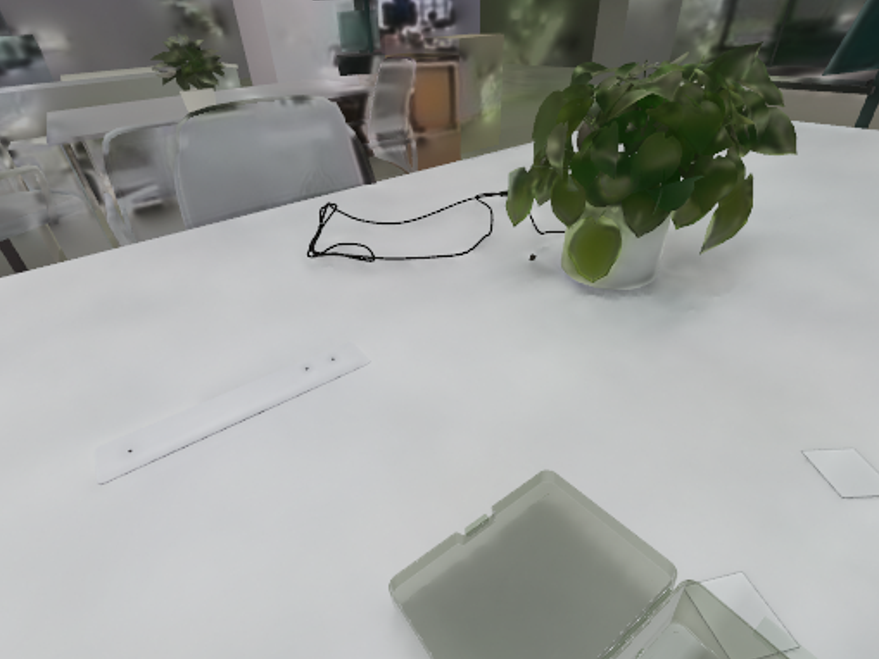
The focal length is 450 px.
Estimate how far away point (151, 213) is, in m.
1.661
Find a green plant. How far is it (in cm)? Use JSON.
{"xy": [632, 204], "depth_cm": 56.1}
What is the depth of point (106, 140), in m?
1.425
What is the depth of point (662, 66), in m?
0.563
